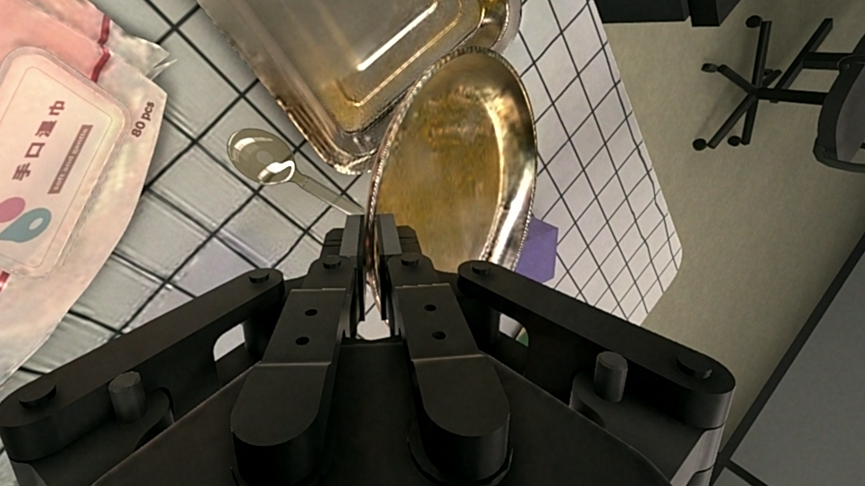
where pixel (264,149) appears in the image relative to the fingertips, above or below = Above
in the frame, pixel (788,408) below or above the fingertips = Below
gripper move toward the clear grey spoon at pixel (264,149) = Left by 2.6 inches, up by 0.3 inches, forward by 4.9 inches
